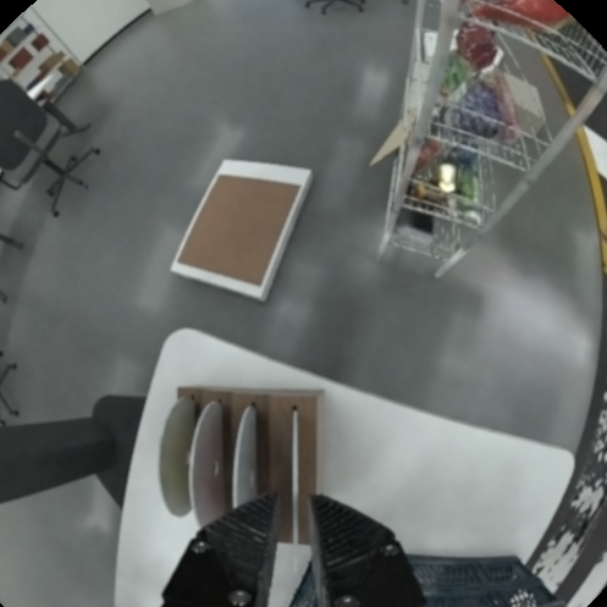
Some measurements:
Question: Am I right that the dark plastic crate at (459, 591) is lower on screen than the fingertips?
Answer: Yes

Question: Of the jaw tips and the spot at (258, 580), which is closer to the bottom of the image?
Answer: The spot at (258, 580)

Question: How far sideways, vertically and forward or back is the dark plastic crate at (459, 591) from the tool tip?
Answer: Right: 171 millimetres, down: 190 millimetres, forward: 64 millimetres

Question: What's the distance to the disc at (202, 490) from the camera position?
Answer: Approx. 175 millimetres

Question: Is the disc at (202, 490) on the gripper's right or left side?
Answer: Left

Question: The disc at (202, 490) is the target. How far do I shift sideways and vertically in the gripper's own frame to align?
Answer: Left: 69 millimetres, down: 33 millimetres

